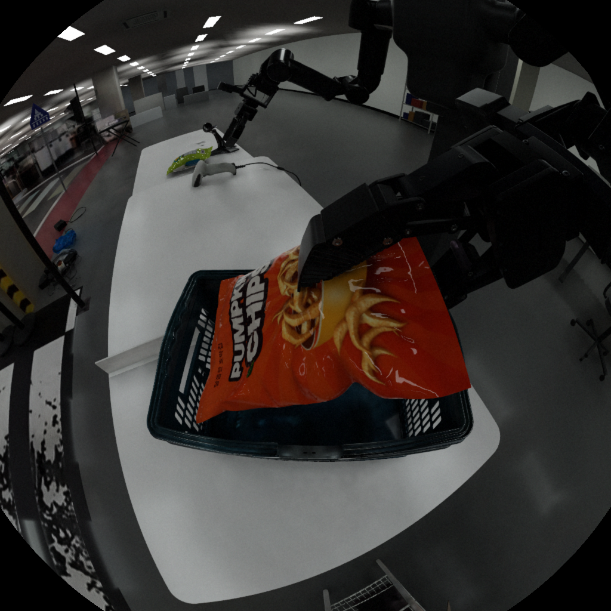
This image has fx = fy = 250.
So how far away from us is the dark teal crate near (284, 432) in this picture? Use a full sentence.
Looking through the camera, the dark teal crate near (284, 432) is about 32.6cm away.
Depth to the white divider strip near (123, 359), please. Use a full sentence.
From the lens, the white divider strip near (123, 359) is about 35.7cm away.
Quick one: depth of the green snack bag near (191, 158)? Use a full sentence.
The green snack bag near (191, 158) lies at roughly 91.8cm from the camera.
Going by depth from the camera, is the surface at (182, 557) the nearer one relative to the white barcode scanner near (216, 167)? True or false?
true
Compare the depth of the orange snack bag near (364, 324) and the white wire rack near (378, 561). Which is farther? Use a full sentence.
Between the orange snack bag near (364, 324) and the white wire rack near (378, 561), the object deeper in the scene is the white wire rack.
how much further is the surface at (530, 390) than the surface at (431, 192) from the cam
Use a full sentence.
Along the optical axis, the surface at (530, 390) is offset behind the surface at (431, 192) by 94.7cm.
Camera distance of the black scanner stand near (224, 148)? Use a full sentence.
The distance from the camera to the black scanner stand near (224, 148) is 107.5cm.
